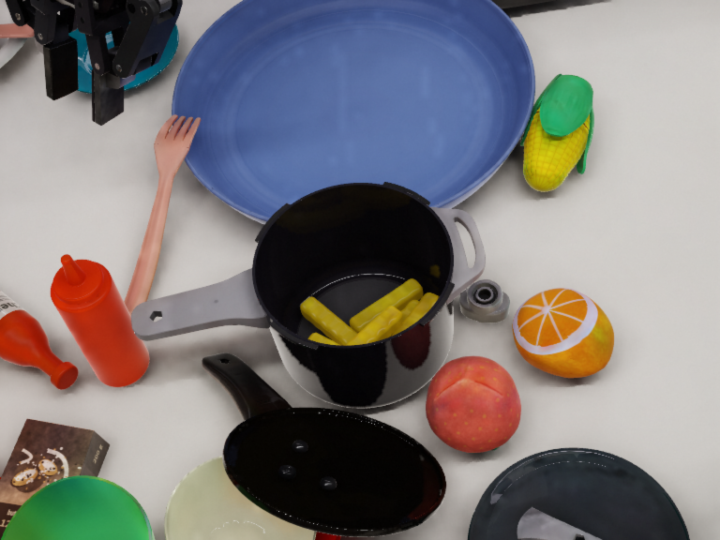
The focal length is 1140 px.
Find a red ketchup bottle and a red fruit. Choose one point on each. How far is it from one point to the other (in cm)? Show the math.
Red ketchup bottle: at (119, 349), depth ≈ 66.9 cm
Red fruit: at (472, 397), depth ≈ 61.4 cm
Difference in the image plane ≈ 20.4 cm
Depth difference = 66.9 - 61.4 = 5.5 cm
Distance = √(difference in the image plane² + depth difference²) = √(20.4² + 5.5²) = 21.1 cm
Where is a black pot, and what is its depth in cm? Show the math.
Position in the image: (365, 242)
Opposite edges: (283, 363), (344, 183)
Size in the image = √((344 - 283)² + (363 - 183)²) = 190 px
True size ≈ 11.1 cm
Depth = focal length · true size / size in the image = 1140 · 11.1 / 190 = 66.6 cm
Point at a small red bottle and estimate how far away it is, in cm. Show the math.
Position in the image: (28, 349)
Opposite edges: (15, 363), (43, 329)
Size in the image = √((43 - 15)² + (363 - 329)²) = 44 px
True size ≈ 2.7 cm
Depth = focal length · true size / size in the image = 1140 · 2.7 / 44 = 70.0 cm
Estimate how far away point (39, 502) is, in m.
0.578
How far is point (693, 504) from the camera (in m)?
0.621
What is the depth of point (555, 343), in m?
0.645
